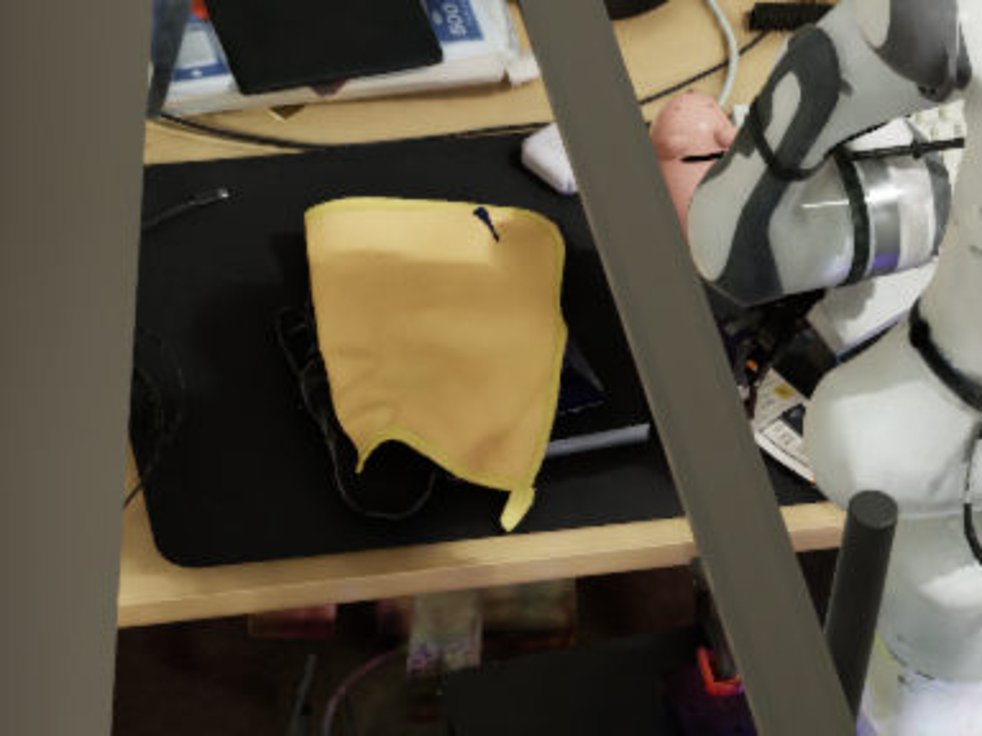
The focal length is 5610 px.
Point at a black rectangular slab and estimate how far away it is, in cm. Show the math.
Position in the image: (303, 14)
Opposite edges: (219, 44), (425, 10)
Apparent size = √((425 − 219)² + (44 − 10)²) = 209 px
Physical size ≈ 16.7 cm
Depth = focal length × physical size ÷ apparent size = 5610 × 16.7 ÷ 209 = 448.3 cm
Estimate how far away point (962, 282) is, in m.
3.554
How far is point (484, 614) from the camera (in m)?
4.952
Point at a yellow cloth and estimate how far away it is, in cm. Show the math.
Position in the image: (446, 379)
Opposite edges: (324, 364), (562, 364)
Apparent size = 562 − 324 = 238 px
Physical size ≈ 17.4 cm
Depth = focal length × physical size ÷ apparent size = 5610 × 17.4 ÷ 238 = 410.1 cm
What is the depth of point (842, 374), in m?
3.643
